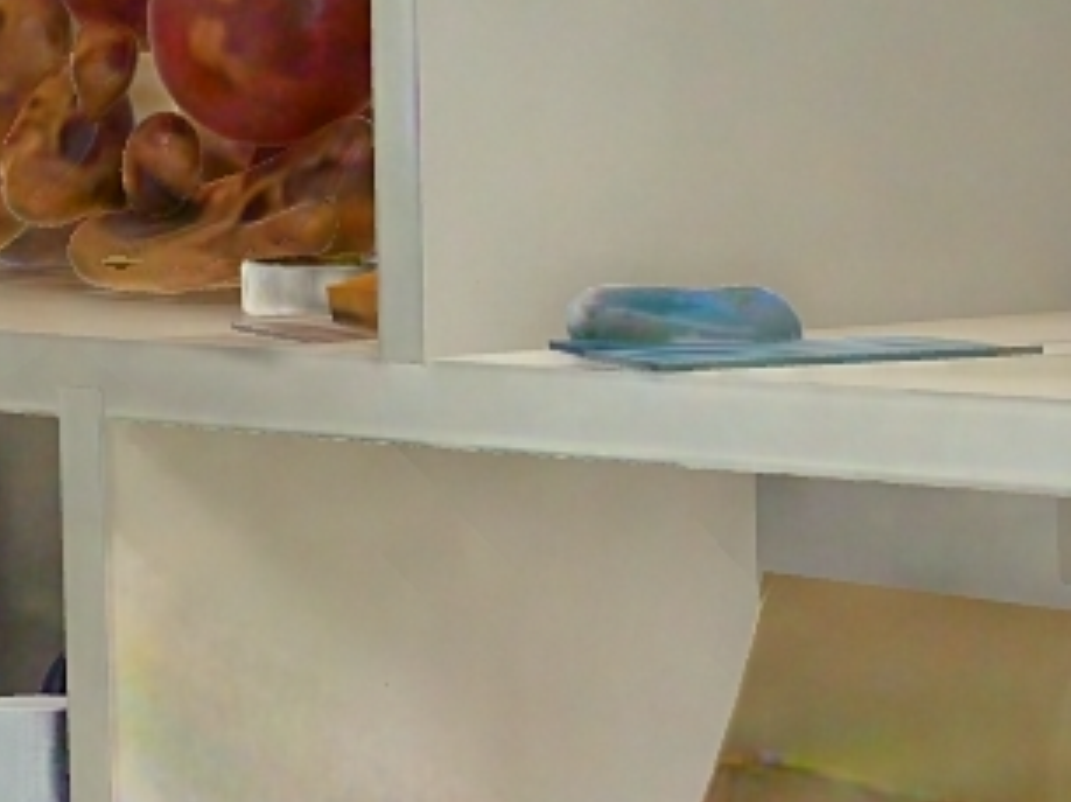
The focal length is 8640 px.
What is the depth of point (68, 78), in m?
2.228
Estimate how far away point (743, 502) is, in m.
2.182
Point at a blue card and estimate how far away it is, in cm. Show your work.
Pixel: (876, 348)
Opposite edges: (574, 356), (1042, 350)
Span in pixels = √((1042 - 574)² + (356 - 350)²) = 468 px
Real span ≈ 10.4 cm
Distance from the camera = focal length × real span / span in pixels = 8640 × 10.4 / 468 = 192.0 cm
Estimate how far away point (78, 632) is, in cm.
208.2
